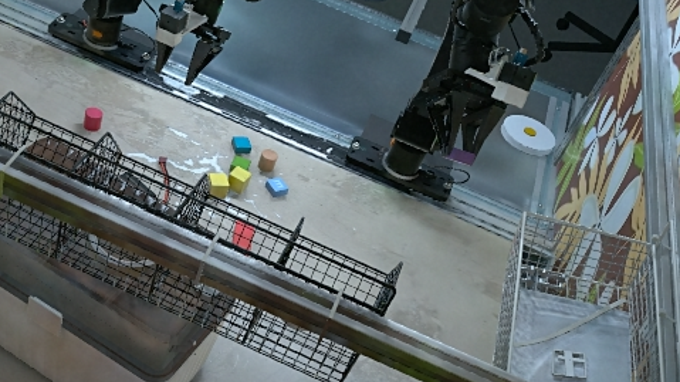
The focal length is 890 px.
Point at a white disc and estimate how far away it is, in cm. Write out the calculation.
Location: (528, 131)
Edge pixels: (504, 123), (552, 147)
Size in the image = sqrt((552 - 504)^2 + (147 - 123)^2) = 54 px
Physical size: about 10.6 cm
Distance from the camera = focal length * physical size / size in the image = 890 * 10.6 / 54 = 174.7 cm
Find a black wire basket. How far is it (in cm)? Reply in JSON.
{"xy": [155, 276], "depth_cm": 88.8}
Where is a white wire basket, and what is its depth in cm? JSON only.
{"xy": [516, 253], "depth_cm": 99.3}
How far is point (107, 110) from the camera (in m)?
1.566
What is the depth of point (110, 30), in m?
1.642
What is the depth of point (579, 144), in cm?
168.0
